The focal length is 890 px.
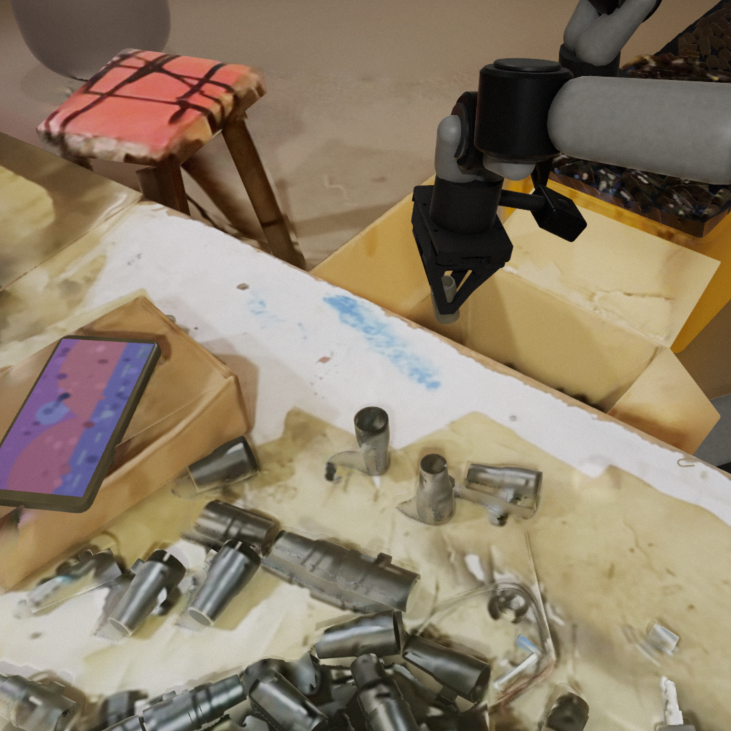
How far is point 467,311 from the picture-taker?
122.6cm

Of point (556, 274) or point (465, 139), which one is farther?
point (556, 274)

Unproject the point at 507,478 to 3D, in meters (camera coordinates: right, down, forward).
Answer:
(0.089, 0.071, 0.559)

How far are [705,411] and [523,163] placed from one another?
433 mm

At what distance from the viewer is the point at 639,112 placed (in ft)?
1.84

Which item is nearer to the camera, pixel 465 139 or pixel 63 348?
pixel 63 348

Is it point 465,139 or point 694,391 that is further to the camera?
point 694,391

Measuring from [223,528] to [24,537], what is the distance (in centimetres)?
12.2

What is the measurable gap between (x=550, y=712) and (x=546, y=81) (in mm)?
390

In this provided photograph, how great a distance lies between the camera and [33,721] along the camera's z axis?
18.69 inches

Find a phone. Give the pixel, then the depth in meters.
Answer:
(86, 403), 0.578 meters

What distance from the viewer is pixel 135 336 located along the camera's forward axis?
2.099 ft

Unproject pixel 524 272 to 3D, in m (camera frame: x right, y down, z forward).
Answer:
(0.204, -0.119, 1.145)

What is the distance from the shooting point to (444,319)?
0.84 meters

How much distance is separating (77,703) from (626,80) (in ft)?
1.65

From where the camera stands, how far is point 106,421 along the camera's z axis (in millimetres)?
565

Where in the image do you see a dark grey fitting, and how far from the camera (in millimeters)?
[377,456], 581 millimeters

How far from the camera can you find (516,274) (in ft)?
3.76

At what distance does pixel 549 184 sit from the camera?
1.68 m
